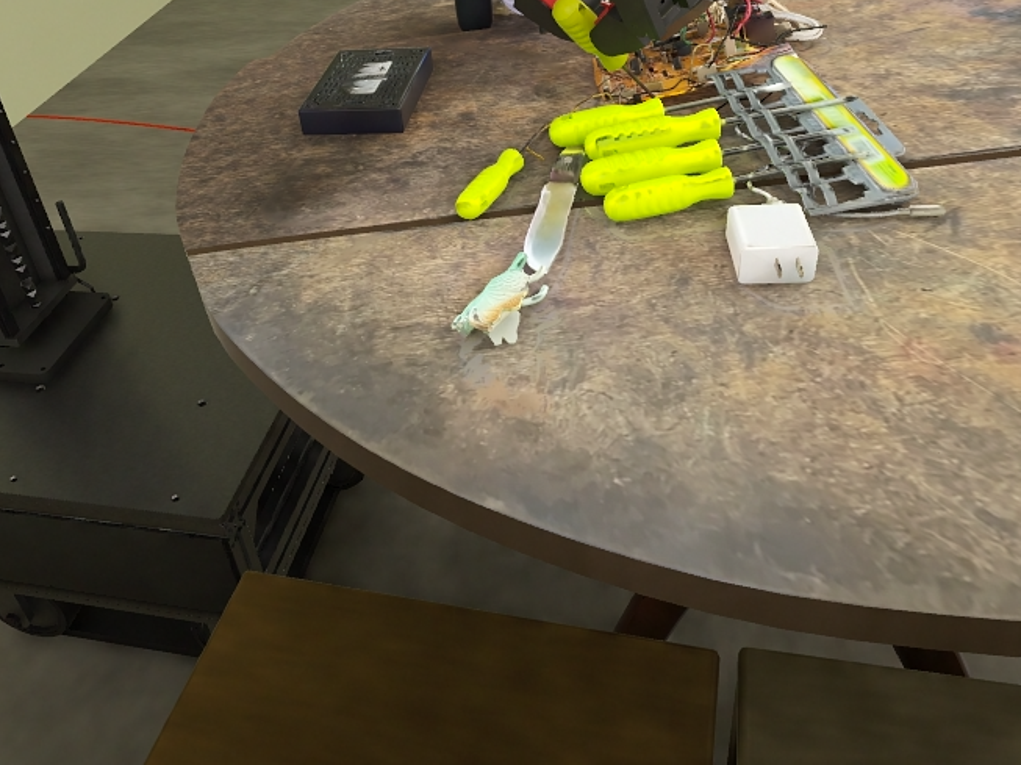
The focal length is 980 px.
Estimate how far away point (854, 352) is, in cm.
56.6
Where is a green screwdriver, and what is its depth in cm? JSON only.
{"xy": [568, 5], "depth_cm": 69.8}
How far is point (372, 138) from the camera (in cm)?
85.3
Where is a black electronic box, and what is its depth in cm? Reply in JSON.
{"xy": [343, 97], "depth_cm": 87.2}
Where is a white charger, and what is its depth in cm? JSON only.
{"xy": [771, 232], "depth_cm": 62.3}
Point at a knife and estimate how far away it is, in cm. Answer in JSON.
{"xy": [548, 235], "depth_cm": 68.2}
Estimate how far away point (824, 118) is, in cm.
73.9
